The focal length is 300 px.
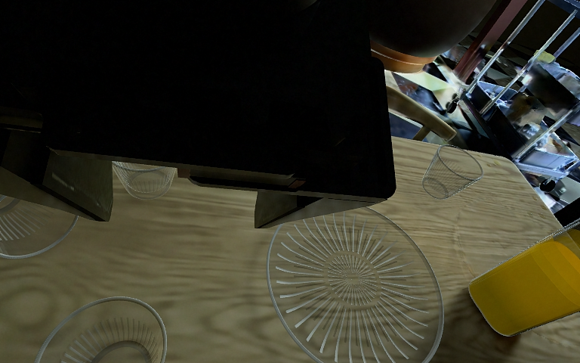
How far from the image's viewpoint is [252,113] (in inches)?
2.50

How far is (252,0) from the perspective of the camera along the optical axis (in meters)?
0.052

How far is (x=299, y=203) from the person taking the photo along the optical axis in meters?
0.103

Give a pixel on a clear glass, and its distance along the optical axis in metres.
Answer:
(443, 174), 0.530 metres

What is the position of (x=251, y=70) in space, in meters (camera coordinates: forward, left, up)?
(0.066, 0.009, 0.024)

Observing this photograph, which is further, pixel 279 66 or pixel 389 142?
pixel 389 142

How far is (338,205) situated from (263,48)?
5.7 centimetres

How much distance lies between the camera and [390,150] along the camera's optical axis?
0.094 meters

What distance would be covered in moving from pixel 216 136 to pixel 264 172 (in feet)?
0.042

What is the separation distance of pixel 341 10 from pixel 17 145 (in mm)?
87

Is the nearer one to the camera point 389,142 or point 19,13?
point 19,13

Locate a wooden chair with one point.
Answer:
(399, 107)

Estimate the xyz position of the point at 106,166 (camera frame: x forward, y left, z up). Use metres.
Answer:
(0.127, 0.077, 0.006)

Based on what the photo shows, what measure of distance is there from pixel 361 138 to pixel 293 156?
0.020 m

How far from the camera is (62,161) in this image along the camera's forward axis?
3.46 inches

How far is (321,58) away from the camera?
7.4cm

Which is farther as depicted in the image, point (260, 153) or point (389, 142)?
point (389, 142)

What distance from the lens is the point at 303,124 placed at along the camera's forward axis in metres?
0.073

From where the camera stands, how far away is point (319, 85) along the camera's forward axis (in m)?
0.071
